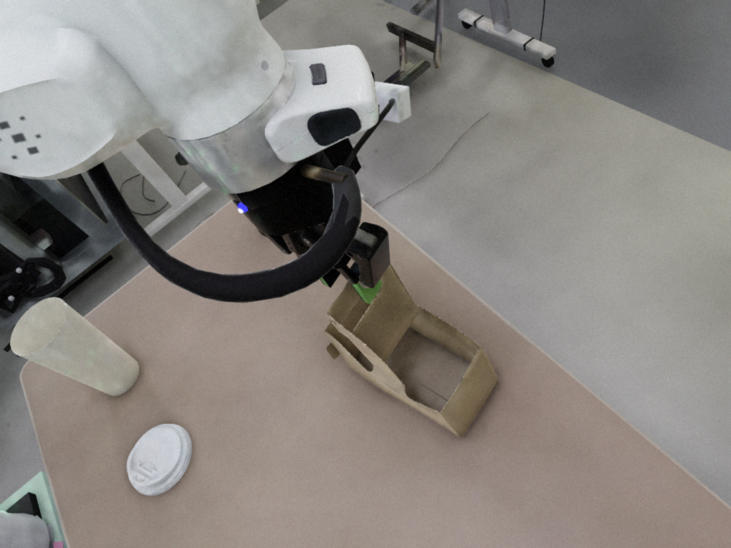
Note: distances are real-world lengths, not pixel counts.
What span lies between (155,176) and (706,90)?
6.604 ft

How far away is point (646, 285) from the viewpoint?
161.1 cm

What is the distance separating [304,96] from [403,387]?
330 mm

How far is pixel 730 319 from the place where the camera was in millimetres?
1484

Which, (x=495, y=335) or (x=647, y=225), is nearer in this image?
(x=495, y=335)

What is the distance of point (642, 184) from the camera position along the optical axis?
5.888 feet

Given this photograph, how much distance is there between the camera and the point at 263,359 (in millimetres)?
783

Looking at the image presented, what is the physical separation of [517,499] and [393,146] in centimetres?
184.7

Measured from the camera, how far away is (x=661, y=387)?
1450 mm

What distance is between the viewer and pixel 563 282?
170.1 cm

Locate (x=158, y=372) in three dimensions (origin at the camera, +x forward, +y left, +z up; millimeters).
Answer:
(833, 300, -144)

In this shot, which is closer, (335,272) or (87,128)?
(87,128)

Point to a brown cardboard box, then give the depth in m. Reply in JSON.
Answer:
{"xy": [364, 335], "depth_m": 0.570}

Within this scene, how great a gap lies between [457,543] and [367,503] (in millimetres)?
106

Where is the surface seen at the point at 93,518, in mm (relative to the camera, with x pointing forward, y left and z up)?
(735, 348, -313)

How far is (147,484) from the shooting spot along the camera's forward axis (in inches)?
28.15

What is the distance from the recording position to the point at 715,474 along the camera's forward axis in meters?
1.308

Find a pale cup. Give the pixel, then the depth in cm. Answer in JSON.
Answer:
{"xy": [58, 328], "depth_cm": 79.0}

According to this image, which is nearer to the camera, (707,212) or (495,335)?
(495,335)
